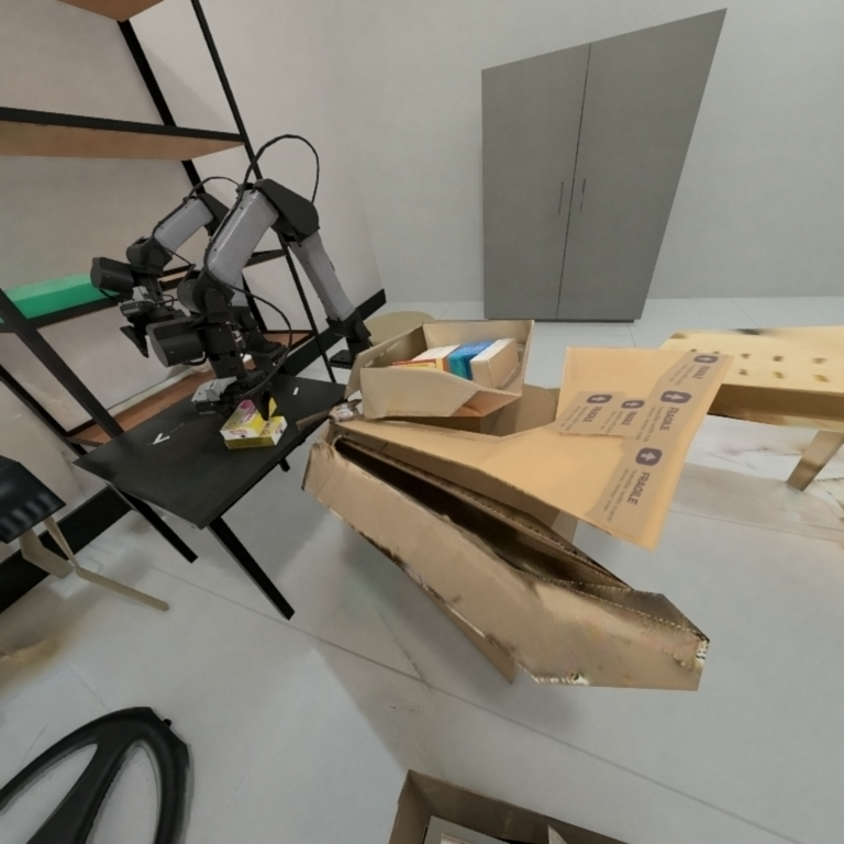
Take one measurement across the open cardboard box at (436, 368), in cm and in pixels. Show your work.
Actual size ~ 33.7 cm
Opposite edges: (351, 371), (526, 366)
Size in the image = sqrt((526 - 351)**2 + (371 - 366)**2) = 175 px
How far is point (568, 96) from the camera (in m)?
1.449
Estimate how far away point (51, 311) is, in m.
0.749
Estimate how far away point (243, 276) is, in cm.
152.9
